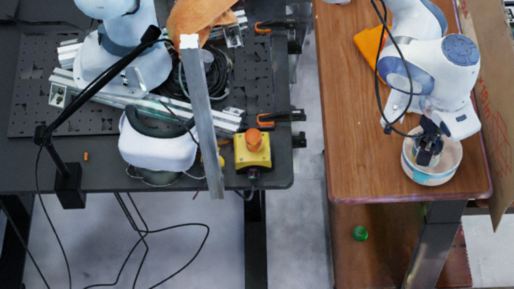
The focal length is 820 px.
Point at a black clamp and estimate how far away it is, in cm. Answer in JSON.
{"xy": [286, 25], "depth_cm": 194.8}
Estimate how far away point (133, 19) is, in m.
1.64
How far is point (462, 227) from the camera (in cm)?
245.5
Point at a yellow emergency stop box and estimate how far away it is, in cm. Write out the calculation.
Pixel: (253, 156)
Opposite edges: (250, 128), (254, 180)
Apparent size = sqrt((254 - 250)**2 + (180 - 128)**2) = 52 px
Physical size ~ 11.4 cm
Distance = focal length * physical size / apparent size = 820 * 11.4 / 52 = 179.8 cm
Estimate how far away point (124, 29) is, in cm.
167.1
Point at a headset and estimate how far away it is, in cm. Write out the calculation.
Pixel: (151, 155)
Opposite edges: (119, 129), (193, 160)
Apparent size = sqrt((193 - 119)**2 + (160 - 129)**2) = 80 px
Physical size ~ 16.9 cm
Distance = focal length * physical size / apparent size = 820 * 16.9 / 80 = 173.2 cm
